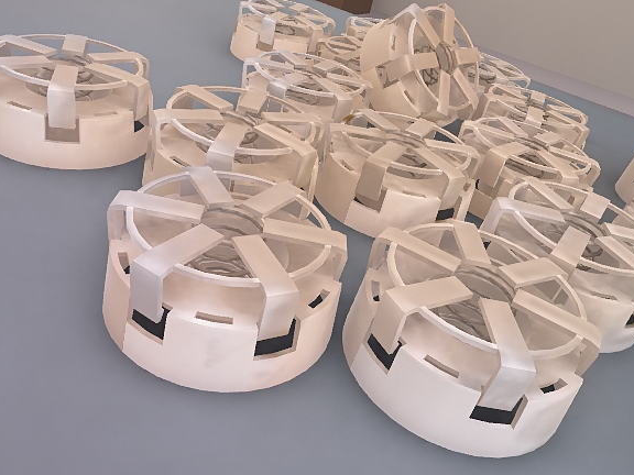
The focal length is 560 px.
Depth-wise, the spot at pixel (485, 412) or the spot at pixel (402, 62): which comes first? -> the spot at pixel (485, 412)
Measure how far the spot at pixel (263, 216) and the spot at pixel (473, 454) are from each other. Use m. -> Just about 0.08 m.
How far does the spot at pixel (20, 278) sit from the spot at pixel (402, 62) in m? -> That's roughly 0.20 m.
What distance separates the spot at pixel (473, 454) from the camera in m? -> That's 0.14 m.
